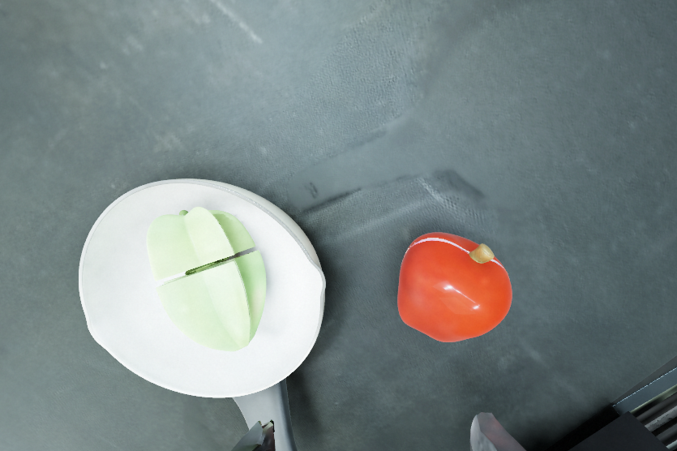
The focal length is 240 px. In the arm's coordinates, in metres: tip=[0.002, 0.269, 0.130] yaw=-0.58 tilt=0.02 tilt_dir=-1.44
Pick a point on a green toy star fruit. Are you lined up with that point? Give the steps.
Green toy star fruit: pixel (174, 250)
Spot straight below the gripper: (367, 301)
Error right in the image ≈ -0.089 m
Error up in the image ≈ 0.052 m
Image right, in the arm's axes = (cos(yaw), sin(yaw)) = (cos(-0.58), sin(-0.58)) = (0.836, -0.548)
Image up, in the arm's axes = (-sin(yaw), cos(yaw)) = (0.548, 0.836)
Move = error right * image right + error up * image up = -0.089 * (0.836, -0.548) + 0.052 * (0.548, 0.836) = (-0.046, 0.092) m
Goal = tip + move = (0.002, 0.269) + (-0.046, 0.092) = (-0.044, 0.361) m
Distance to move = sqrt((-0.046)^2 + 0.092^2) = 0.103 m
Lined up (within 0.02 m)? 0.103 >= 0.02, so no
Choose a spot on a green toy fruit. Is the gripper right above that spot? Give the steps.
Green toy fruit: pixel (225, 308)
Spot straight below the gripper: (367, 301)
Error right in the image ≈ -0.070 m
Error up in the image ≈ 0.022 m (measured in the arm's xy plane; from this camera angle, the point appears below the landing spot)
Image right, in the arm's axes = (cos(yaw), sin(yaw)) = (cos(-0.58), sin(-0.58)) = (0.836, -0.548)
Image up, in the arm's axes = (-sin(yaw), cos(yaw)) = (0.548, 0.836)
Move = error right * image right + error up * image up = -0.070 * (0.836, -0.548) + 0.022 * (0.548, 0.836) = (-0.046, 0.057) m
Goal = tip + move = (0.002, 0.269) + (-0.046, 0.057) = (-0.044, 0.326) m
Distance to move = sqrt((-0.046)^2 + 0.057^2) = 0.073 m
Lined up (within 0.02 m)? 0.073 >= 0.02, so no
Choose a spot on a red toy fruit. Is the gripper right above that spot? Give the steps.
Red toy fruit: pixel (435, 270)
Spot straight below the gripper: (367, 301)
Error right in the image ≈ 0.029 m
Error up in the image ≈ 0.044 m
Image right, in the arm's axes = (cos(yaw), sin(yaw)) = (cos(-0.58), sin(-0.58)) = (0.836, -0.548)
Image up, in the arm's axes = (-sin(yaw), cos(yaw)) = (0.548, 0.836)
Move = error right * image right + error up * image up = 0.029 * (0.836, -0.548) + 0.044 * (0.548, 0.836) = (0.048, 0.021) m
Goal = tip + move = (0.002, 0.269) + (0.048, 0.021) = (0.050, 0.290) m
Distance to move = sqrt(0.048^2 + 0.021^2) = 0.052 m
Lined up (within 0.02 m)? 0.052 >= 0.02, so no
